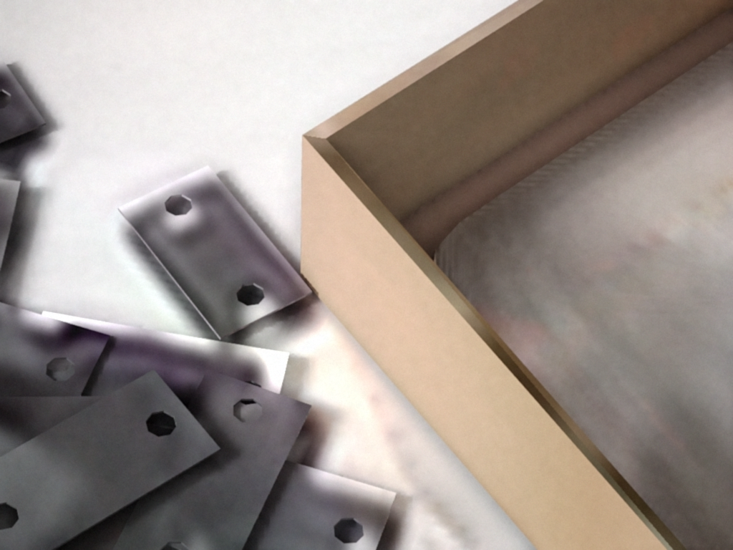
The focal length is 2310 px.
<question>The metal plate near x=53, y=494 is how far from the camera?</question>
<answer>That's 42.8 centimetres.</answer>
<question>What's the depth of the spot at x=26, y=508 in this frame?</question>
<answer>That's 42.5 centimetres.</answer>
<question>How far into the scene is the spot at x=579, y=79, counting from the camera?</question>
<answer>It's roughly 49.5 centimetres from the lens.</answer>
